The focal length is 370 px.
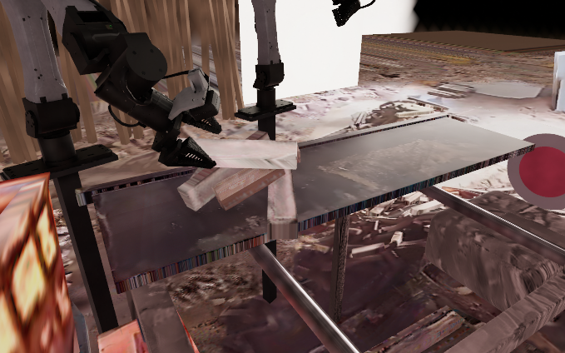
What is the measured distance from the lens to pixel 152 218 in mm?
645

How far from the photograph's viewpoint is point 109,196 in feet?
2.342

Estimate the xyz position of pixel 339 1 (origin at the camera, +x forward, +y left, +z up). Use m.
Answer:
(0.885, -0.137, 0.423)

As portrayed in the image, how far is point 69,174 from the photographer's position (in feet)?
2.714

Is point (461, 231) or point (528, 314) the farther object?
point (461, 231)

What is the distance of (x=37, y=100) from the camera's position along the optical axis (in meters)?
0.716

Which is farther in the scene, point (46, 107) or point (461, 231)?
point (461, 231)

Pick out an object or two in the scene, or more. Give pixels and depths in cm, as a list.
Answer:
- wooden offcut [230, 151]: 65.6 cm

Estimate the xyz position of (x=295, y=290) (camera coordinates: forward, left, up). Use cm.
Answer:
(55.1, -2.0, -16.8)

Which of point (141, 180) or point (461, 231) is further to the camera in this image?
point (461, 231)

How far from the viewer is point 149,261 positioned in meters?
0.541

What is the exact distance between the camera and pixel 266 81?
114.2 cm

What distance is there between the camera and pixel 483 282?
2.748 feet

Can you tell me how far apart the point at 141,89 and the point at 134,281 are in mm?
265

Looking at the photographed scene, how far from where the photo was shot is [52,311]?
54.8cm

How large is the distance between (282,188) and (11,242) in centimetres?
39.6

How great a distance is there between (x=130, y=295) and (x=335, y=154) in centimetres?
59.9

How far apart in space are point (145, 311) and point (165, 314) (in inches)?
1.13
